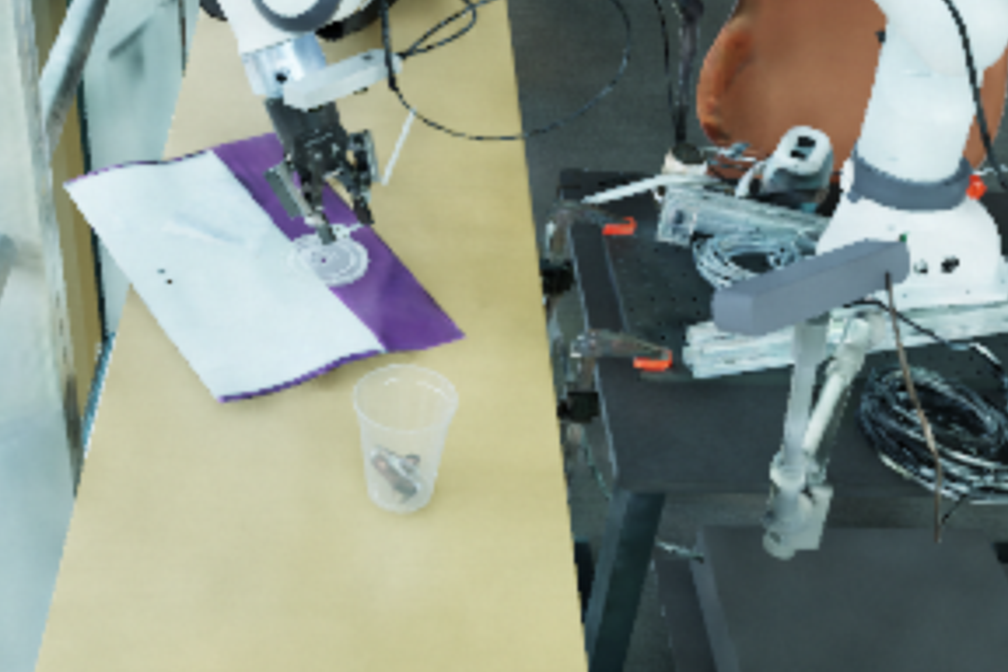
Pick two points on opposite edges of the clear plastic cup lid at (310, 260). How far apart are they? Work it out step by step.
Real span ≈ 9.9 cm
Opposite edges: (280, 260), (367, 260)
Span in the image = 367 - 280 = 87 px
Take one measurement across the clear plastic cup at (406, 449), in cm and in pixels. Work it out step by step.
Real span ≈ 13.7 cm
Opposite edges: (406, 364), (406, 510)
Span in the image = 510 - 364 = 146 px
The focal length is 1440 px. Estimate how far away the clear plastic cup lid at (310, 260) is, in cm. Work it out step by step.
Distance from the camera = focal length * real span / span in the image = 1440 * 9.9 / 87 = 163.9 cm
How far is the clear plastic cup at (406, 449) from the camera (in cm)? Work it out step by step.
Distance from the camera = focal length * real span / span in the image = 1440 * 13.7 / 146 = 135.1 cm
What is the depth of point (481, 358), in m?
1.56
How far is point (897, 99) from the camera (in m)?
1.51
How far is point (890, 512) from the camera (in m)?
2.54
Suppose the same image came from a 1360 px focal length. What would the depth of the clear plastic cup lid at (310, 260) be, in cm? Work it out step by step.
Distance from the camera = focal length * real span / span in the image = 1360 * 9.9 / 87 = 154.8 cm
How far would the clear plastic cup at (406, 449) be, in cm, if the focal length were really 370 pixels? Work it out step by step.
Distance from the camera = focal length * real span / span in the image = 370 * 13.7 / 146 = 34.7 cm
